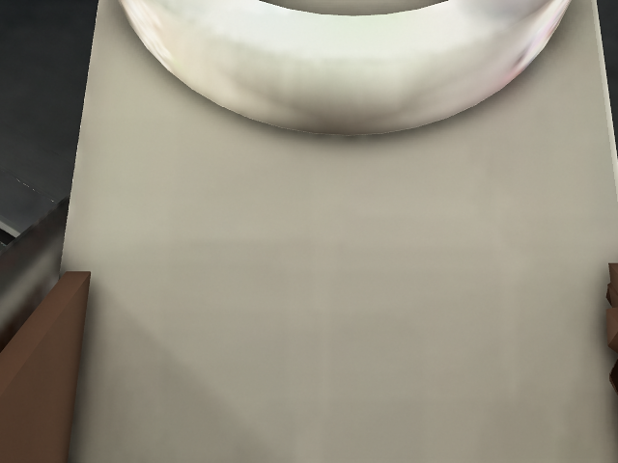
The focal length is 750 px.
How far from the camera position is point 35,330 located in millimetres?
52

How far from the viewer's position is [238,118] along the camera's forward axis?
0.065 metres

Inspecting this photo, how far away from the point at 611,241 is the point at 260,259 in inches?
1.13

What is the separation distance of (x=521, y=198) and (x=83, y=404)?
0.126 feet

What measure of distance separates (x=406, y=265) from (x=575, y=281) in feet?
0.045

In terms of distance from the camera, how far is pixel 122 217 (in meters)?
0.062

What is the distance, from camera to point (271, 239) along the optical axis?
0.061 metres

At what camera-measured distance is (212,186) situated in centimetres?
6.3

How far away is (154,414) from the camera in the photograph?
0.186 feet

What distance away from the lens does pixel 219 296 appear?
0.060m

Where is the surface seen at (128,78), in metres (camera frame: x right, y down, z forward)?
(-0.016, -0.013, 0.066)

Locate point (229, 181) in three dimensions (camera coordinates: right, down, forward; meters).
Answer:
(-0.007, -0.004, 0.063)

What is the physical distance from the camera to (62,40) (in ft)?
0.623

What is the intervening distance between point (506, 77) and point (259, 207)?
24 mm
